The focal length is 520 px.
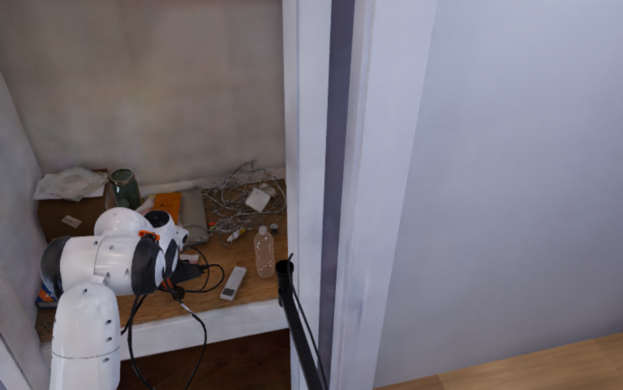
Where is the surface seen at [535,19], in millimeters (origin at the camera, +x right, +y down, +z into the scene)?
(547, -426, 1262)

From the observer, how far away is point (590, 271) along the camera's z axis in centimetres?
205.0

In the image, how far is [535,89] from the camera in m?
1.400

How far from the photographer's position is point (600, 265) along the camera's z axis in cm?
203.8

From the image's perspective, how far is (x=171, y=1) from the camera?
160.8 centimetres

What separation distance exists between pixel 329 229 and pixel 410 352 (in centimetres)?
99.4

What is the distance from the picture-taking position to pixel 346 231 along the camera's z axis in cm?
129.4

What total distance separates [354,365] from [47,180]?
47.64 inches

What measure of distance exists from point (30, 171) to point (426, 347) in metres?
1.622

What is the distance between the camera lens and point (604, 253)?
1994mm

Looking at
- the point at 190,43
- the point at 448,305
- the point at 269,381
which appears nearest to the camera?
the point at 190,43

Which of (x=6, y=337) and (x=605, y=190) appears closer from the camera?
(x=6, y=337)

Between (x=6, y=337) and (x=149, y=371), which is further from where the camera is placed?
(x=149, y=371)

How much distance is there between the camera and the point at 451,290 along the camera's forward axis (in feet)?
6.228

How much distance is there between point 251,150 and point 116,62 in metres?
0.589

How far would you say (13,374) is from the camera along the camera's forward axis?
1.379m

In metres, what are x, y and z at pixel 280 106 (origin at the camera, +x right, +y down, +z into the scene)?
(-0.117, -0.332, 1.935)
